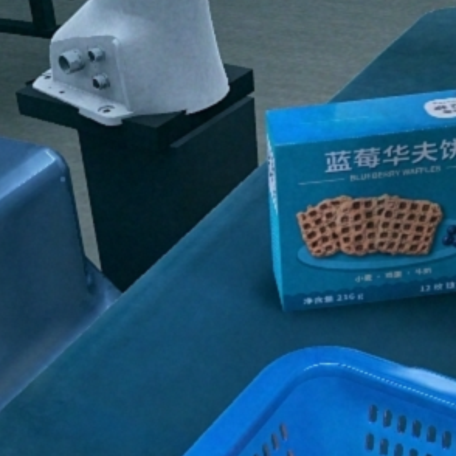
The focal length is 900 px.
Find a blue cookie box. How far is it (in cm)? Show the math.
Position in the image: (414, 221)
Opposite edges: (383, 98), (405, 297)
Apparent size = sqrt((405 - 383)**2 + (297 - 98)**2) = 200 px
Actual size ~ 14.7 cm
Depth = focal length * actual size / apparent size = 900 * 14.7 / 200 = 66.2 cm
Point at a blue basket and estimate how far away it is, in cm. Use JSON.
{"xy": [335, 391], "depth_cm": 44.5}
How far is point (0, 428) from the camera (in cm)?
56.9
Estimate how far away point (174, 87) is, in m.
0.91
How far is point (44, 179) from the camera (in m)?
0.83
